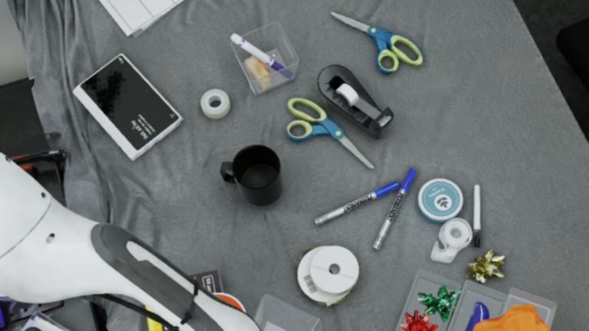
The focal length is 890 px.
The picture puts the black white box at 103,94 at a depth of 5.5 feet.
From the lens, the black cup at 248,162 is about 5.2 feet away.
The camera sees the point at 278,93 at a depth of 5.5 feet.
